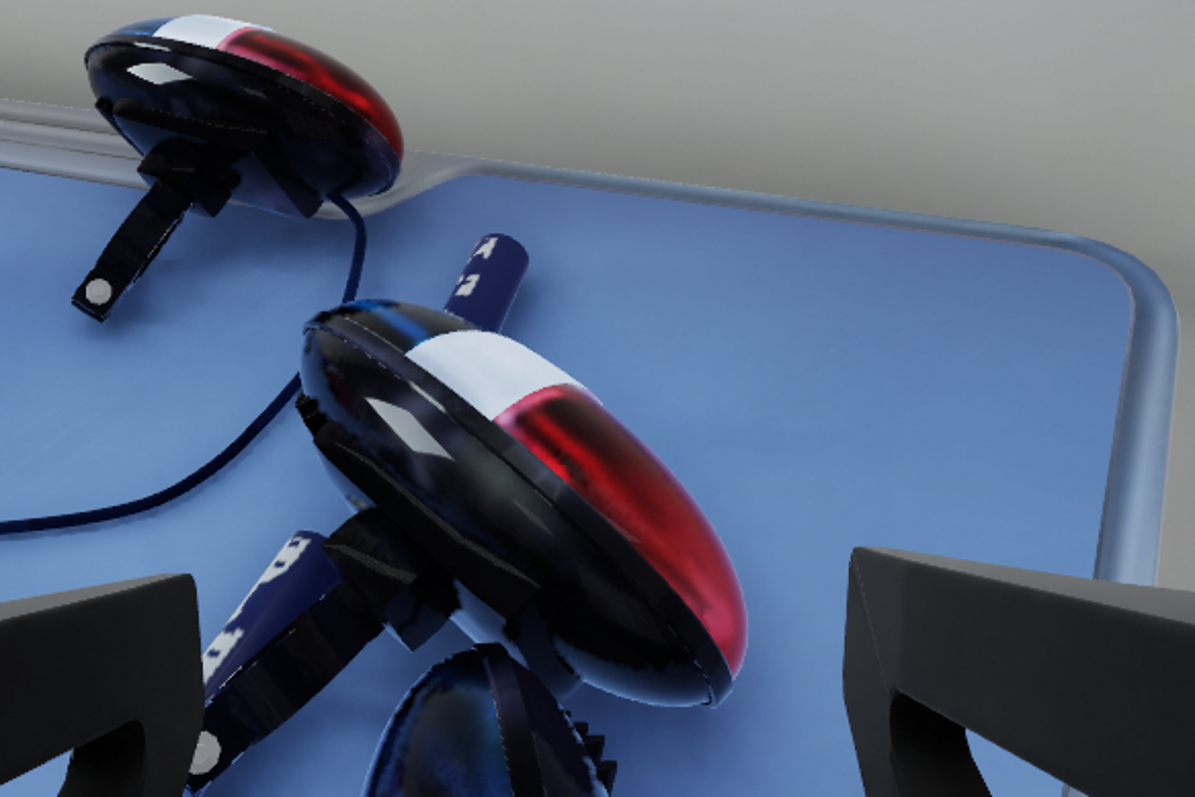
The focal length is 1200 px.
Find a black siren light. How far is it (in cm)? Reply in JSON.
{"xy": [501, 466], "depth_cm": 18.0}
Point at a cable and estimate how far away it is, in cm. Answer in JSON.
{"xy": [246, 433], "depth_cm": 26.6}
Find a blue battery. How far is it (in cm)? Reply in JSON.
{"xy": [505, 267], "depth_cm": 28.2}
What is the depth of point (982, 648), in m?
0.073
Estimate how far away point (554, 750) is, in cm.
14.9
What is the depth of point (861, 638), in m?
0.100
